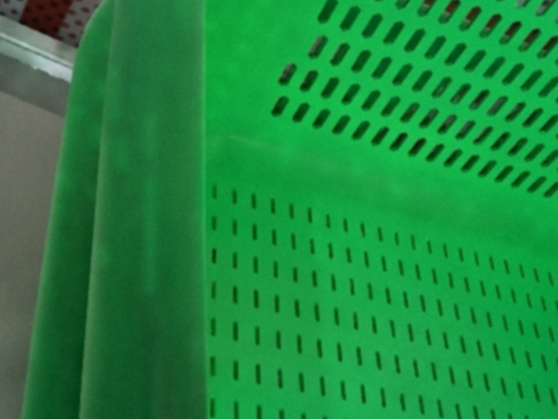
Let me know the depth of the point at (62, 307). A rough figure will do. Don't use digits.
Sixteen centimetres.
Depth estimate for the green basket seen at (533, 353), please. A rough figure will do. Don't use digits.
Twenty-eight centimetres.
please estimate depth for the point at (358, 219)
A rough figure will do. Don't use digits.
Twenty-eight centimetres.
Please determine whether the point at (116, 16) is closer to the camera than the point at (554, 376). Answer yes or no.
Yes.
what is distance between the green basket seen at (533, 353) and the point at (407, 302)
A rough figure will do. Don't use digits.
Five centimetres.
Find the distance between the point at (258, 204) and the camera. A rough figure will do. Don't use digits.
Twenty-six centimetres.
From where this photo was taken, how far away is the point at (529, 225)? A rough figure will do. Don't use digits.
Thirty-one centimetres.
